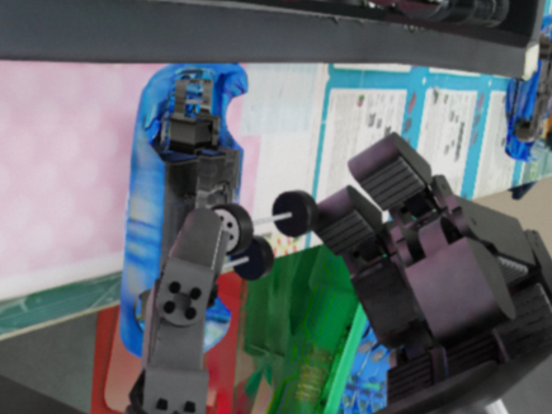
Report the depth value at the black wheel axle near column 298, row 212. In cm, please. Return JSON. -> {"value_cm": 35.2}
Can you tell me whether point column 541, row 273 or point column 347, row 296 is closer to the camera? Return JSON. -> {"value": "point column 541, row 273"}
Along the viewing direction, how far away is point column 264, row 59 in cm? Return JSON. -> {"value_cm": 25.7}
